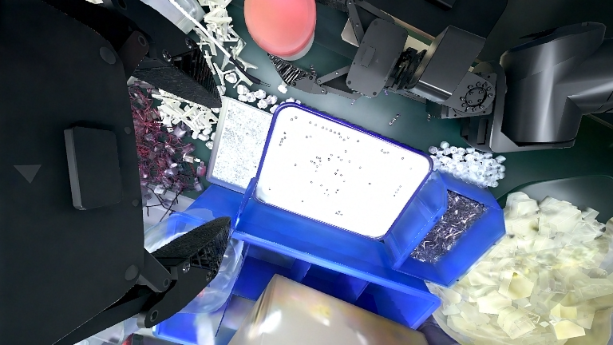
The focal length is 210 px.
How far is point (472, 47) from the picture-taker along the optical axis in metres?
0.148

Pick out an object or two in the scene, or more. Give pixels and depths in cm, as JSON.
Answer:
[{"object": "small blue bin", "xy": [407, 226], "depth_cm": 41.0}, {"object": "small light grey tray", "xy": [213, 157], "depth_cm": 39.1}]

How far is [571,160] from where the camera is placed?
383mm

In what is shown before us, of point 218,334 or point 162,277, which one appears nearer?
point 162,277

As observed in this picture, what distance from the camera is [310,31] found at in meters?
0.232

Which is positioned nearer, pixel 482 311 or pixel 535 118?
pixel 535 118

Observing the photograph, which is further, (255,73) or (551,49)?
(255,73)

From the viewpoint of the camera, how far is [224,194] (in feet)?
1.346

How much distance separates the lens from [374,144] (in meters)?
0.375

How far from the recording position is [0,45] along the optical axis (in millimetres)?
41

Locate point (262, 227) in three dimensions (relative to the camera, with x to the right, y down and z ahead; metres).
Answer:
(-0.077, 0.097, 0.369)

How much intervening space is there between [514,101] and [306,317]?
39.4cm

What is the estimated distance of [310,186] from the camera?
0.421 m

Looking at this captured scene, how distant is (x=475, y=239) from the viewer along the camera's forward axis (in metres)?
0.391

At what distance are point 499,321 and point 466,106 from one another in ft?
1.415

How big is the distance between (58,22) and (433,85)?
0.643ft

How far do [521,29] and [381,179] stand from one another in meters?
1.146

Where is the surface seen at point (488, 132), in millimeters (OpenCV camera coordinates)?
(216, -47, 246)
